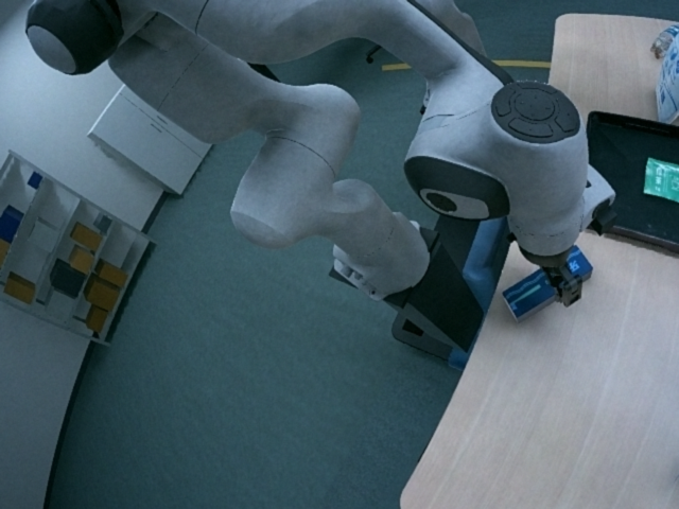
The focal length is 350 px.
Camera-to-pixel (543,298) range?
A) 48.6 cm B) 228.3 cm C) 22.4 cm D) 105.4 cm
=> A
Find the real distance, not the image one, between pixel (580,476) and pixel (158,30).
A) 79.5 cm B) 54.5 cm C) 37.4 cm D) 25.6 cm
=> A
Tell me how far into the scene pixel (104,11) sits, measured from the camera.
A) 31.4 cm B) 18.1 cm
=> B
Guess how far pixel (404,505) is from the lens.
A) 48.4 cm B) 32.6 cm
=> A
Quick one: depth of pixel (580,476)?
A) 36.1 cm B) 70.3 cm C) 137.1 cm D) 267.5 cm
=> A
